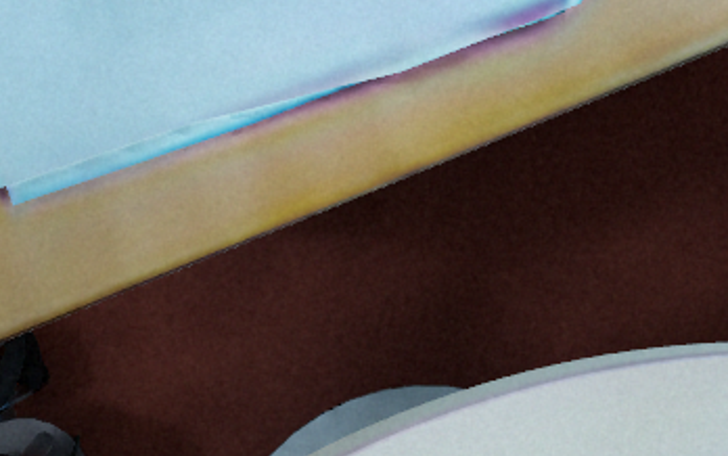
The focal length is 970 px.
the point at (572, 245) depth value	113.9 cm.
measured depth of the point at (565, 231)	113.7 cm.
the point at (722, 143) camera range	115.5 cm.
